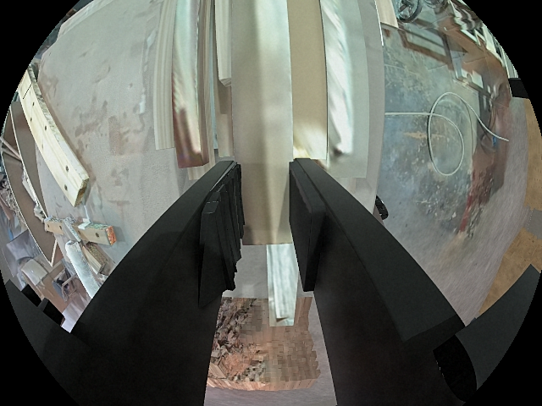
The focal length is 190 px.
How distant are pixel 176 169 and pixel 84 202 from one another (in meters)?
0.198

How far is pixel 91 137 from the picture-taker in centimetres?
17.3

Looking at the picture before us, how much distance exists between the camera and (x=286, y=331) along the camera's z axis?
1.061 metres

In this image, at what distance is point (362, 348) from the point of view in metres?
0.018

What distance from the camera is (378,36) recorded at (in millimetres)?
143

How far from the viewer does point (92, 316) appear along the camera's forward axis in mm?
12

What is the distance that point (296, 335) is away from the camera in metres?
1.023

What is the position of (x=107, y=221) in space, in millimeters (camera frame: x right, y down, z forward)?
(-250, 28, 217)

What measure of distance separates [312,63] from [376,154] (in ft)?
0.431

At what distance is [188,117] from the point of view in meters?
0.117

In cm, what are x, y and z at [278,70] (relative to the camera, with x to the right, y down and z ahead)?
(0.3, -5.3, 6.4)

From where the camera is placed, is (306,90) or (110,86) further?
(110,86)

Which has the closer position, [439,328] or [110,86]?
[439,328]

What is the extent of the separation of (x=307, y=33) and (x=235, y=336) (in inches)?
41.31

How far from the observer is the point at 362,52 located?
10.9 centimetres

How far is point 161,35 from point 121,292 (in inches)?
7.14

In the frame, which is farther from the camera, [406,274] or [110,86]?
[110,86]
